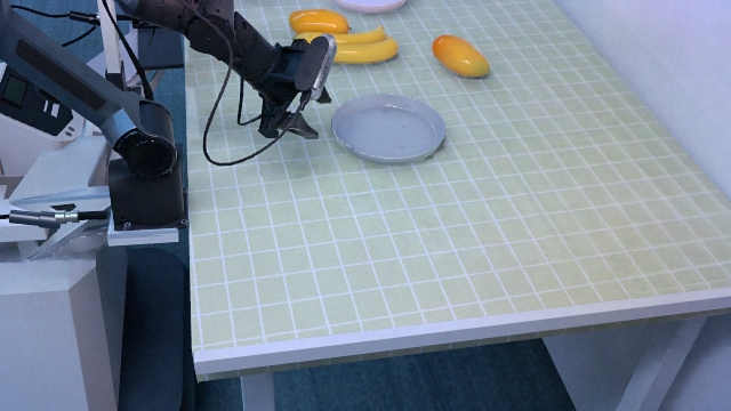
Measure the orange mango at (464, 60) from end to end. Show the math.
Actual size ≈ 11.2 cm
Opposite edges: (437, 37), (481, 75)
Size in the image = √((481 − 437)² + (75 − 37)²) = 58 px
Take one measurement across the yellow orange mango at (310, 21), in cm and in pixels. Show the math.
Actual size ≈ 11.4 cm
Opposite edges: (289, 21), (348, 21)
Size in the image = 348 − 289 = 59 px
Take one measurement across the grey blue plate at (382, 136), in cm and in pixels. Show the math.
Actual size ≈ 18.3 cm
Opposite edges: (332, 129), (445, 129)
Size in the image = 445 − 332 = 113 px
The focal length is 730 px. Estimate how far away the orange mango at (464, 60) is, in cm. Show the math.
Depth = focal length × actual size / size in the image = 730 × 11.2 / 58 = 141.0 cm
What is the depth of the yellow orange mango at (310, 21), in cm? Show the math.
Depth = focal length × actual size / size in the image = 730 × 11.4 / 59 = 141.1 cm
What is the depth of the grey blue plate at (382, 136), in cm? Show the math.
Depth = focal length × actual size / size in the image = 730 × 18.3 / 113 = 118.2 cm
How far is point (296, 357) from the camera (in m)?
0.87
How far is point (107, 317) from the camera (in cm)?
134.5
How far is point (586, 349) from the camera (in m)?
1.62
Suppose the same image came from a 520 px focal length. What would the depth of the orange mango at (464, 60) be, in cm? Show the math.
Depth = focal length × actual size / size in the image = 520 × 11.2 / 58 = 100.4 cm
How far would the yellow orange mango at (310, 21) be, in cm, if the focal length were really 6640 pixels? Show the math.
Depth = focal length × actual size / size in the image = 6640 × 11.4 / 59 = 1283.0 cm
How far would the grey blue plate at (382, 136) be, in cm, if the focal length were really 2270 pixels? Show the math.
Depth = focal length × actual size / size in the image = 2270 × 18.3 / 113 = 367.6 cm
